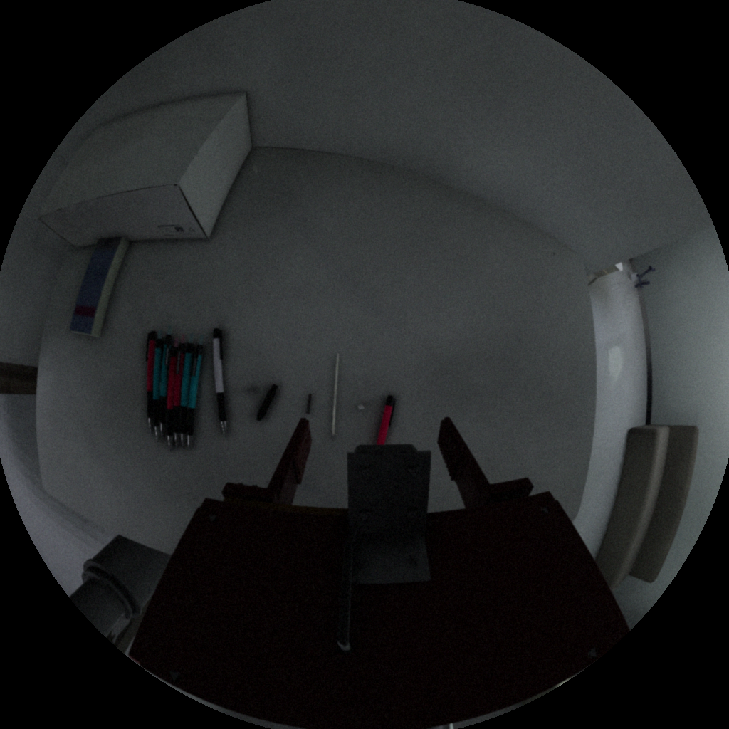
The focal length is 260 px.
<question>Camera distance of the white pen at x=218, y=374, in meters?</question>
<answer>Its depth is about 0.277 meters.</answer>
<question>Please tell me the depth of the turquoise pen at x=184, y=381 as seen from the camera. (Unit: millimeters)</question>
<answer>That's 266 millimeters.</answer>
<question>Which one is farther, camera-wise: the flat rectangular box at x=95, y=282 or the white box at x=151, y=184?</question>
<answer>The flat rectangular box.</answer>
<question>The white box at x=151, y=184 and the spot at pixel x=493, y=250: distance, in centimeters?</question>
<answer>Roughly 52.2 centimeters.</answer>
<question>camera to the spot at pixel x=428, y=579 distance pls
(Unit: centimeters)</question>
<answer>Approximately 6.2 centimeters.</answer>
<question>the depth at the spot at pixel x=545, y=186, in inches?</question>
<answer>About 12.7 inches from the camera.</answer>
